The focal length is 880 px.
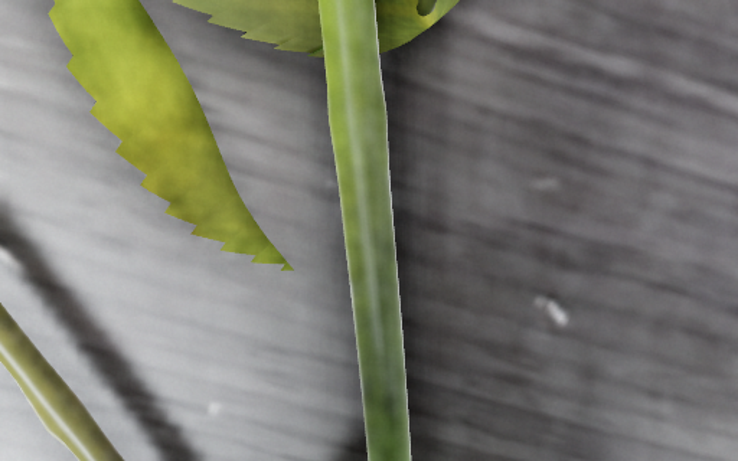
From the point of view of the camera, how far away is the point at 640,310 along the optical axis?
0.100 meters

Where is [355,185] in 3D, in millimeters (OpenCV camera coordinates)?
(-1, -4, 81)

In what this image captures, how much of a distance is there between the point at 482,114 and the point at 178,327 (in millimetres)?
41

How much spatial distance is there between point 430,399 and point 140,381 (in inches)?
1.32

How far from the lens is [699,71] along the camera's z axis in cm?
9.1

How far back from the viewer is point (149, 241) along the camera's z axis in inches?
3.74

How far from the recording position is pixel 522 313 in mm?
100

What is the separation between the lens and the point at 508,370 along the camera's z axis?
0.336ft

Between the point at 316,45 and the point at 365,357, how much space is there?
0.031 meters

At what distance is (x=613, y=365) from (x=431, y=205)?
3.0 cm

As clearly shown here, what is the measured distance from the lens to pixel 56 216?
3.68 inches

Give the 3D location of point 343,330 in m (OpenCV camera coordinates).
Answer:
(-0.003, 0.011, 0.100)

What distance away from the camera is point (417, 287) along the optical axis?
0.098 meters

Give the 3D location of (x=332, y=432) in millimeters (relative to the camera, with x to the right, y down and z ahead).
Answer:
(-4, 24, 104)

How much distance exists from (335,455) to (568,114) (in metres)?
0.048

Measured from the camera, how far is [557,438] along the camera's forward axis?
0.106 meters

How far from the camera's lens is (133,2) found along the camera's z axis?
0.085 m
